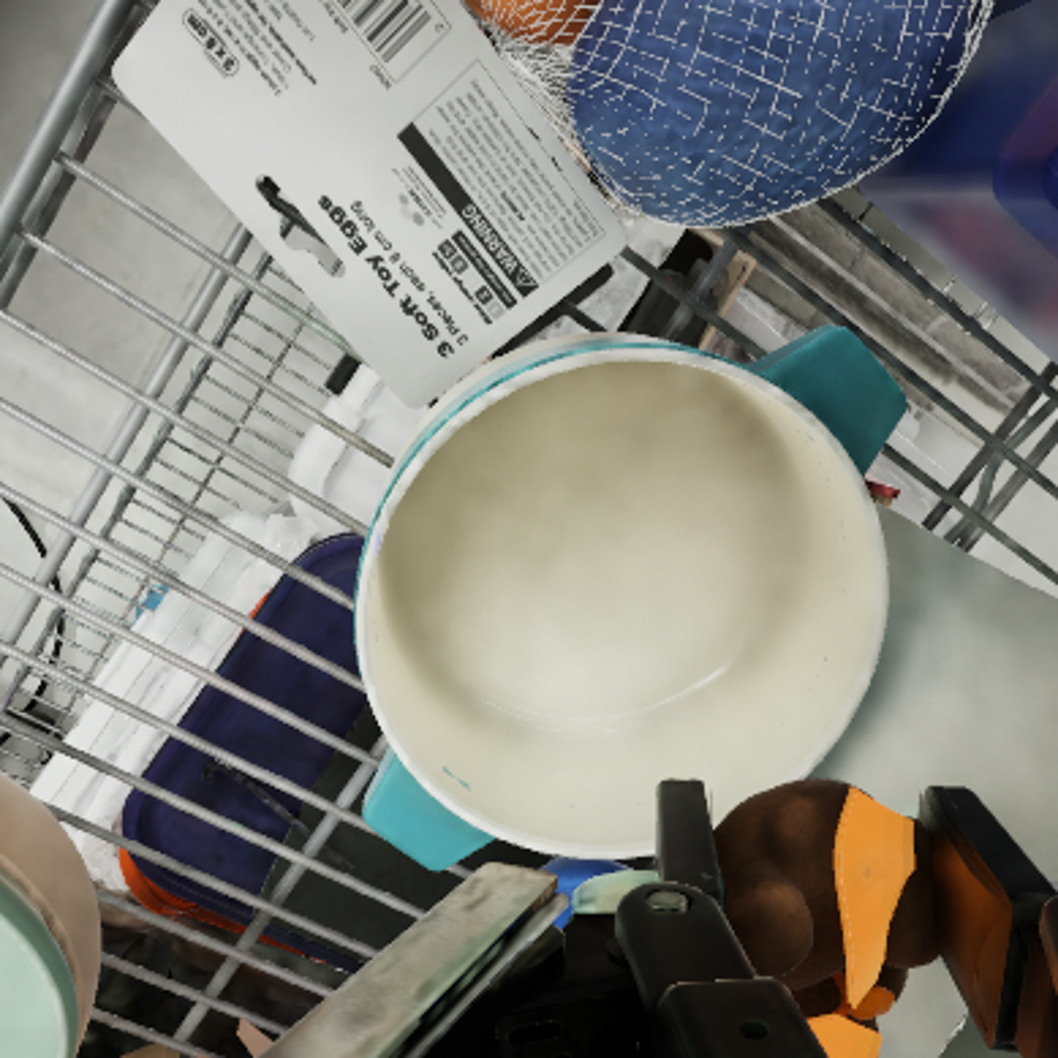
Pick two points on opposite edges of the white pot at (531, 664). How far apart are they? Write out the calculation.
Actual size ≈ 12.5 cm
Edges: (353, 606), (889, 588)
Size in the image = sqrt((889 - 353)^2 + (606 - 588)^2) = 536 px
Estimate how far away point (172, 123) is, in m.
0.24
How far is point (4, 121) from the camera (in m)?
0.86
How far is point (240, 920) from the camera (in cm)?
74.2
